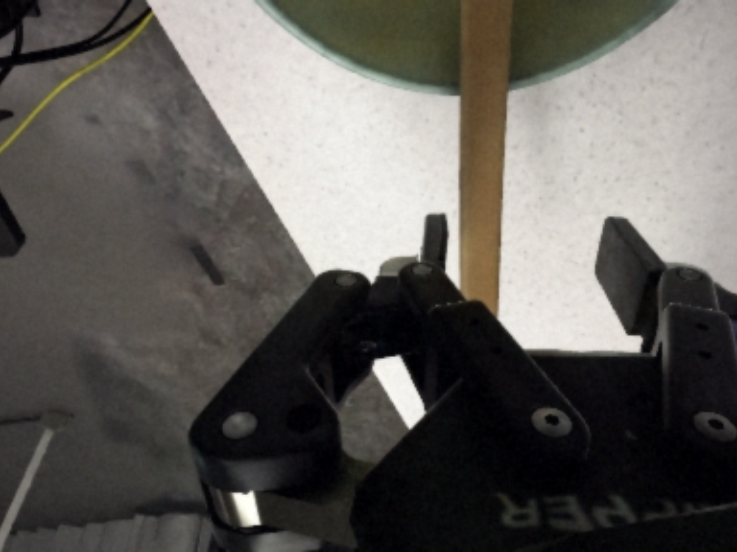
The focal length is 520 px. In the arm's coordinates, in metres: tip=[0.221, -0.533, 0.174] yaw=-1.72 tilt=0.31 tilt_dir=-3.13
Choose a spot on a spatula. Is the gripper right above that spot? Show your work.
Spatula: pixel (484, 20)
Spot straight below the gripper: (479, 58)
Error right in the image ~ -0.013 m
Error up in the image ~ 0.053 m
Image right, in the arm's axes = (cos(yaw), sin(yaw)) = (cos(-1.72), sin(-1.72)) = (-0.149, -0.989)
Image up, in the arm's axes = (-sin(yaw), cos(yaw)) = (0.989, -0.149)
Move = error right * image right + error up * image up = -0.013 * (-0.149, -0.989) + 0.053 * (0.989, -0.149) = (0.054, 0.005) m
Target = tip + move = (0.221, -0.533) + (0.054, 0.005) = (0.275, -0.528) m
Distance to move = sqrt(0.054**2 + 0.005**2) = 0.054 m
Lined up (within 0.02 m)? 0.054 >= 0.02, so no
